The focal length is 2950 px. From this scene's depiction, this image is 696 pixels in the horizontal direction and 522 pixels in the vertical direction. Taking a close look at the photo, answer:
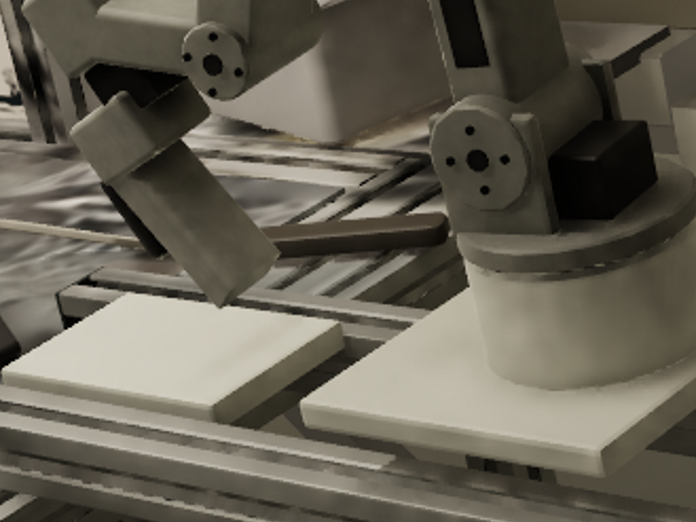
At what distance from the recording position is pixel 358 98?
1442 mm

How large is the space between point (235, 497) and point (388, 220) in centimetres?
26.2

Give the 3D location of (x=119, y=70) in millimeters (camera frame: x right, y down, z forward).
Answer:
(-81, -68, 1048)

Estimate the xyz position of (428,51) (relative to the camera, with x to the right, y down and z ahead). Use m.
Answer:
(0.040, -0.104, 1.460)

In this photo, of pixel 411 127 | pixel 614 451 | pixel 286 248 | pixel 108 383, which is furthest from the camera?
pixel 411 127

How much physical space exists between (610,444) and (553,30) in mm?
143

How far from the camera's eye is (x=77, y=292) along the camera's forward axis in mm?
1247

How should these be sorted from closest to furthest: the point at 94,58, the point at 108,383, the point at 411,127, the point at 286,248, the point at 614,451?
the point at 614,451
the point at 94,58
the point at 108,383
the point at 286,248
the point at 411,127

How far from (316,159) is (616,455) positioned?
54.1 centimetres

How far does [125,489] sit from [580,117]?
24.4cm

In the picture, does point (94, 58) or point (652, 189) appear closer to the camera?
point (652, 189)

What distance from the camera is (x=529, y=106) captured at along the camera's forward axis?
95.7cm

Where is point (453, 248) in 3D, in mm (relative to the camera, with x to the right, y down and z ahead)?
(47, -6, 1310)

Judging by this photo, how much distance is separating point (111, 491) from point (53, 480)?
0.031 m

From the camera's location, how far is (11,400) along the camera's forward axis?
1.151m

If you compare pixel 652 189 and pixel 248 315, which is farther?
pixel 248 315

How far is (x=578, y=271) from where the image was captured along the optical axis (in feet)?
3.118

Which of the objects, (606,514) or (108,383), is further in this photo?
(108,383)

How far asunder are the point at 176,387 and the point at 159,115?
117 millimetres

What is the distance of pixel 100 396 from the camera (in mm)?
1134

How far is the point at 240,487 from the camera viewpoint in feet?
3.433

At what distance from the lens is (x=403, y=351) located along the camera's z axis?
3.369 ft

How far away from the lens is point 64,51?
1.050 m
